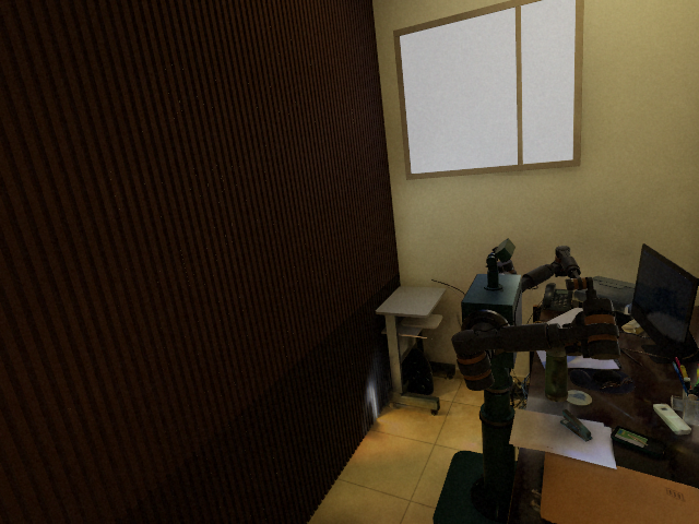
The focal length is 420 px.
hey which is further back, the black container seen at <653, 449> or the green water bottle seen at <556, 379>
(1) the green water bottle
(2) the black container
Answer: 1
How far is the black bag seen at <424, 380> from me, looking through this camera?
(1) 2.97 m
(2) 1.73 m
(3) 1.02 m
Answer: 1
What's the spatial distance between the black container seen at <653, 449> and the black bag seen at <424, 380>?
(1) 5.62 m
(2) 2.51 m
(3) 3.75 m
(4) 1.68 m
Answer: 4
